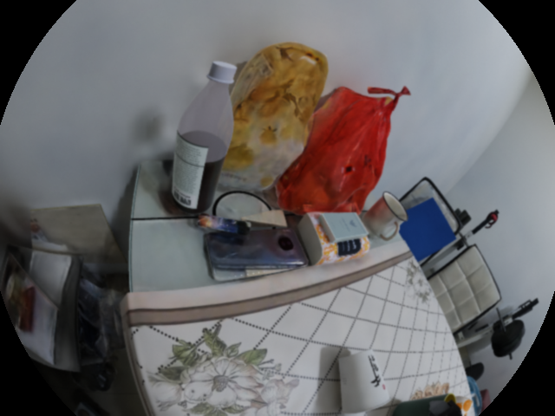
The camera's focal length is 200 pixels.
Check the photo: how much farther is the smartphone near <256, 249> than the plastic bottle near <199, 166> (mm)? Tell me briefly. Approximately 70 millimetres.
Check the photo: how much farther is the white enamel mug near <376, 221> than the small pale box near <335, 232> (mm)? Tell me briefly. Approximately 125 millimetres.
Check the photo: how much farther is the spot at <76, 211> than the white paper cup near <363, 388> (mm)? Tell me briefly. Approximately 169 millimetres.
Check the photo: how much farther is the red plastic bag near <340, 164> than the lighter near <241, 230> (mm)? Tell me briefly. Approximately 54 millimetres.
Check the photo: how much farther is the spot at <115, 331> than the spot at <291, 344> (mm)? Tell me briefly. Approximately 215 millimetres.
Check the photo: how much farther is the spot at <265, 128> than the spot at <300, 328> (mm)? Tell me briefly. Approximately 44 millimetres.
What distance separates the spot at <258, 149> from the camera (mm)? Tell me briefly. Looks like 323 millimetres.
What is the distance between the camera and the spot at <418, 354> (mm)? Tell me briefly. It's roughly 278 millimetres from the lens.
